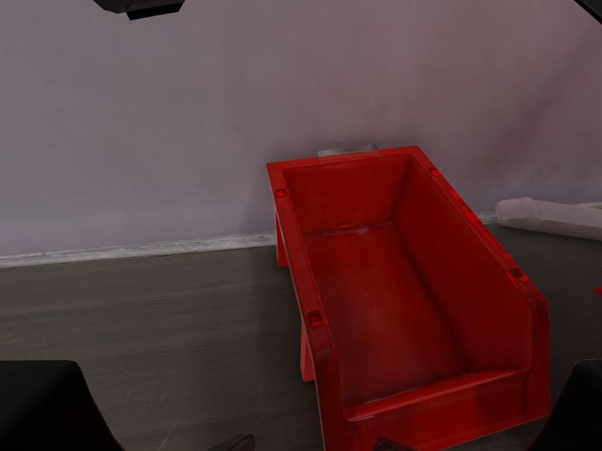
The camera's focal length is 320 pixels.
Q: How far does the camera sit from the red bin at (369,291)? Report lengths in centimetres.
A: Maybe 24.3 centimetres.
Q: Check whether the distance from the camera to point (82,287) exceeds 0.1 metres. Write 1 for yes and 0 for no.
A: 1
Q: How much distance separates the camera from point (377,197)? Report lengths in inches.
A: The depth is 10.4 inches.
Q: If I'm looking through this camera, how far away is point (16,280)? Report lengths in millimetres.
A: It's 251 millimetres away.
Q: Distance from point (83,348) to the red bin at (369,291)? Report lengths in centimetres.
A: ~20.0 centimetres
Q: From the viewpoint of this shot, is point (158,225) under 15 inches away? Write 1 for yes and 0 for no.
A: 1
